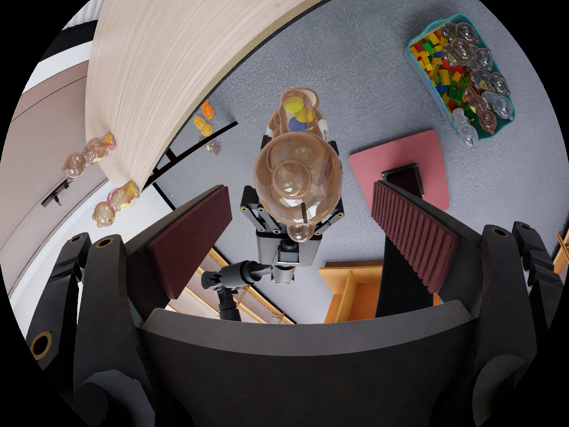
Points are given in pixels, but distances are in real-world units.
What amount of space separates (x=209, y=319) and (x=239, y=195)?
1547 mm

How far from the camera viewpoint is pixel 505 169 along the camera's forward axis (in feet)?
1.788

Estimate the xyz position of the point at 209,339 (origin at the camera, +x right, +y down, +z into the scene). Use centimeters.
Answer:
(-1.0, 1.7, 2.1)

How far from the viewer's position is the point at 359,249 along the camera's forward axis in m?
1.379

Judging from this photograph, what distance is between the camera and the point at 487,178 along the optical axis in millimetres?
637

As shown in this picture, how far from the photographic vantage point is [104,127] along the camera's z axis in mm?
383

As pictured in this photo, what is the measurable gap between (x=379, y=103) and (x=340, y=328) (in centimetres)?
95.4

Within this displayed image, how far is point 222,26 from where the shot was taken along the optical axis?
0.148m

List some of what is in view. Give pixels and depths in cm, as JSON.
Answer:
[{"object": "clear bear coin bank", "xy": [468, 140], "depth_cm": 41.5}, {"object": "teal container", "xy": [417, 37], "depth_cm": 33.1}, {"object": "brown bear coin bank", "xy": [314, 174], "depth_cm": 12.5}]

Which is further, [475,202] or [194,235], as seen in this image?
[475,202]

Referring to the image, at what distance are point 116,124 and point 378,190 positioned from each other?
1.922 ft

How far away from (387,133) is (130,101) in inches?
37.92

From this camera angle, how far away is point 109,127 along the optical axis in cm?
37.0

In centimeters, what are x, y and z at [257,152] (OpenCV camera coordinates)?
(-16.6, -37.8, 117.8)

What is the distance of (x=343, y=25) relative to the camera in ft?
1.772

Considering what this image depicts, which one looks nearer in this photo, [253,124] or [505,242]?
[505,242]

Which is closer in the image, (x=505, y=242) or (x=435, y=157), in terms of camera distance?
(x=505, y=242)

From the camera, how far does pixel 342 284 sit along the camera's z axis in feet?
5.212
